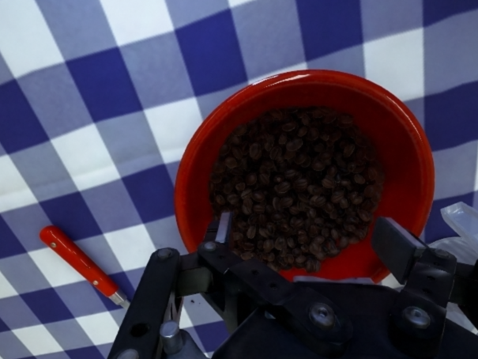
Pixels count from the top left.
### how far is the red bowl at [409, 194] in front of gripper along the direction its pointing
Approx. 0.8 cm

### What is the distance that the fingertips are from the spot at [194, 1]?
Approx. 15.5 cm

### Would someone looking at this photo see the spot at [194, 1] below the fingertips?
No

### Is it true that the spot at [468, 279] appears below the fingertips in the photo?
Yes

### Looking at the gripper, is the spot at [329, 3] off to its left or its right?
Right

